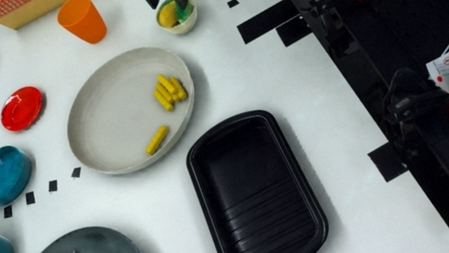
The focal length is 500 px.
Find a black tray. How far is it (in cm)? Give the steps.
Location: (264, 189)
Opposite edges: (206, 222), (303, 173)
Span in the image = sqrt((303 - 206)**2 + (222 - 173)**2) = 109 px
Actual span ~ 15.3 cm
Distance from the camera = focal length * actual span / span in the image = 500 * 15.3 / 109 = 70.2 cm
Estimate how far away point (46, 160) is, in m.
0.926
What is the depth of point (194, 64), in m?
0.897
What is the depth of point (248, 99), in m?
0.814
